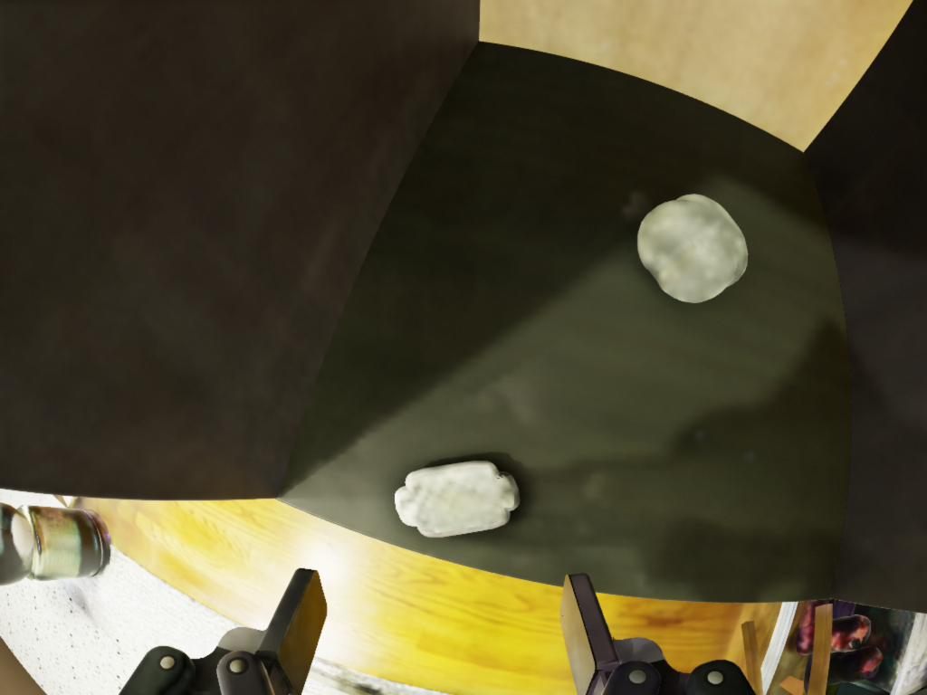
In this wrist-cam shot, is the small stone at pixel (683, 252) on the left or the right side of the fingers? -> Right, I think.
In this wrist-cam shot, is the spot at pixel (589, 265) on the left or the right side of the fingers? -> Right, I think.
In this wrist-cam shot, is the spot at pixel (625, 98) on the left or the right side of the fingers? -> Right, I think.
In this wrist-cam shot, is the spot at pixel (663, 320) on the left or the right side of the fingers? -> Right, I think.
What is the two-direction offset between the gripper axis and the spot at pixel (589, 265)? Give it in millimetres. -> It's 77 millimetres right and 101 millimetres up in the gripper's frame.
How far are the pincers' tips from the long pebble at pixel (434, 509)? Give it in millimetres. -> 41 millimetres.
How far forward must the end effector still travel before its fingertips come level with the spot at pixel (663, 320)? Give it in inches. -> 3.9 inches forward.
